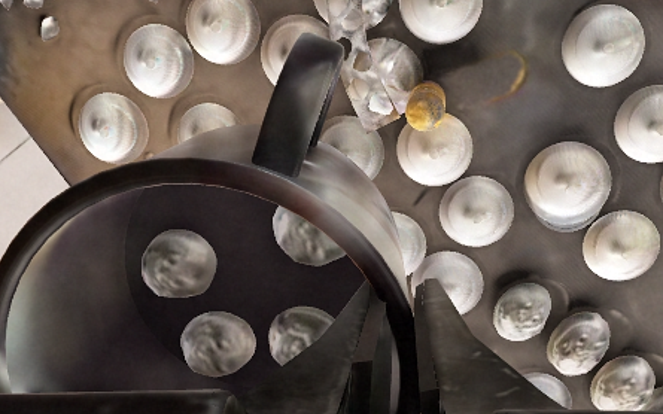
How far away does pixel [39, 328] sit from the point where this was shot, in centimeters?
It's about 14.6 cm away.

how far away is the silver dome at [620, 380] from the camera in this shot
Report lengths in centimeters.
It's 27.5 cm away.

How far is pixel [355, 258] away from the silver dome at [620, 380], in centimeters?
roughly 19.9 cm

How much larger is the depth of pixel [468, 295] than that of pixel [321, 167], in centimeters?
My estimate is 13.1 cm.

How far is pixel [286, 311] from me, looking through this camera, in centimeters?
About 18.8 cm from the camera.

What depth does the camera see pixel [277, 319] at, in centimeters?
Approximately 18.7 cm.

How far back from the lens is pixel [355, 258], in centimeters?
I'd say 12.1 cm.

